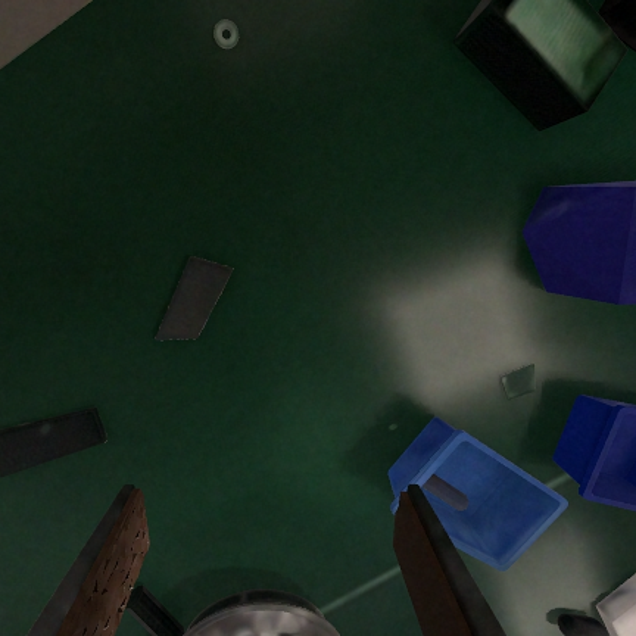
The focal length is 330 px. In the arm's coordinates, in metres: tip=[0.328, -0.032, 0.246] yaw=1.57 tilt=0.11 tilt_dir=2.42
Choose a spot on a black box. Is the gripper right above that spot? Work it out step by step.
Black box: pixel (507, 37)
Where the gripper would land: (261, 346)
Error right in the picture ≈ 0.167 m
Error up in the picture ≈ 0.226 m
Picture right, in the arm's axes = (cos(yaw), sin(yaw)) = (cos(1.57), sin(1.57)) = (0.001, 1.000)
Picture up, in the arm's axes = (-sin(yaw), cos(yaw)) = (-1.000, 0.001)
Move = error right × picture right + error up × picture up = 0.167 × (0.001, 1.000) + 0.226 × (-1.000, 0.001) = (-0.226, 0.167) m
New position = tip + move = (0.328, -0.032) + (-0.226, 0.167) = (0.102, 0.135) m
Distance to move = √((-0.226)² + 0.167²) = 0.281 m
Lined up (within 0.02 m)? 0.281 ≥ 0.02, so no
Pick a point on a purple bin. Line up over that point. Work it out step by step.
Purple bin: pixel (577, 236)
Where the gripper would land: (261, 346)
Error right in the picture ≈ 0.248 m
Error up in the picture ≈ 0.096 m
Picture right, in the arm's axes = (cos(yaw), sin(yaw)) = (cos(1.57), sin(1.57)) = (0.001, 1.000)
Picture up, in the arm's axes = (-sin(yaw), cos(yaw)) = (-1.000, 0.001)
Move = error right × picture right + error up × picture up = 0.248 × (0.001, 1.000) + 0.096 × (-1.000, 0.001) = (-0.096, 0.248) m
New position = tip + move = (0.328, -0.032) + (-0.096, 0.248) = (0.232, 0.216) m
Distance to move = √((-0.096)² + 0.248²) = 0.266 m
Lined up before the move (within 0.02 m)? 0.266 ≥ 0.02, so no
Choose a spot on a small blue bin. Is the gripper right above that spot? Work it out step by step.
Small blue bin: pixel (622, 451)
Where the gripper would land: (261, 346)
Error right in the picture ≈ 0.379 m
Error up in the picture ≈ -0.123 m
Picture right, in the arm's axes = (cos(yaw), sin(yaw)) = (cos(1.57), sin(1.57)) = (0.001, 1.000)
Picture up, in the arm's axes = (-sin(yaw), cos(yaw)) = (-1.000, 0.001)
Move = error right × picture right + error up × picture up = 0.379 × (0.001, 1.000) + (-0.123) × (-1.000, 0.001) = (0.123, 0.379) m
New position = tip + move = (0.328, -0.032) + (0.123, 0.379) = (0.451, 0.347) m
Distance to move = √(0.123² + 0.379²) = 0.398 m
Lined up (within 0.02 m)? 0.398 ≥ 0.02, so no
